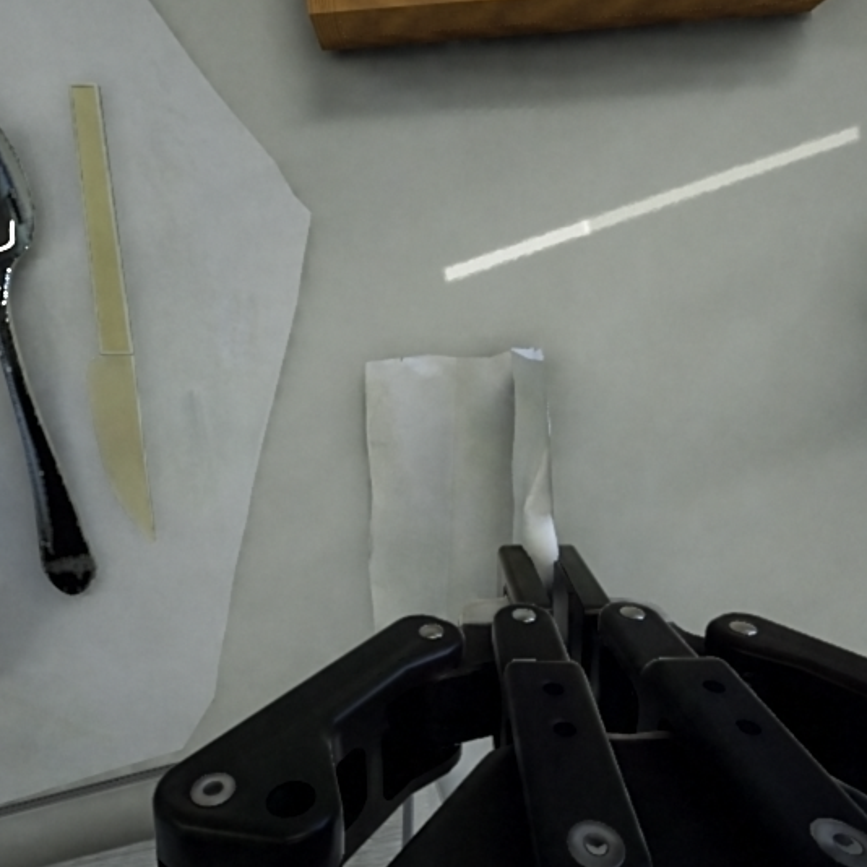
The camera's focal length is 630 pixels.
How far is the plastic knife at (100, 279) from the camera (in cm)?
20.3
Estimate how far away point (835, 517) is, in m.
0.23
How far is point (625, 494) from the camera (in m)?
0.23
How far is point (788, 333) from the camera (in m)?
0.22
